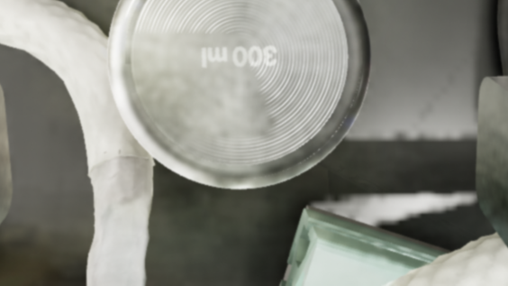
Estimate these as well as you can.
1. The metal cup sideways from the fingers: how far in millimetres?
Right 2 mm.
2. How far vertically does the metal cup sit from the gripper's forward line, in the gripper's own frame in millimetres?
Up 1 mm.
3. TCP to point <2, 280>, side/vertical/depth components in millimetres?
Left 76 mm / down 75 mm / forward 77 mm.
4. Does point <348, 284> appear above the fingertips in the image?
No.
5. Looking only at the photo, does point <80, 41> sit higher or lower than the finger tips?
Higher.
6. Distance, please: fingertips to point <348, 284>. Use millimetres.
Roughly 64 mm.
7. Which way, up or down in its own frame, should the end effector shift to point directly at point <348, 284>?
Down.
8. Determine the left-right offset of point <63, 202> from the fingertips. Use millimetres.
Left 58 mm.
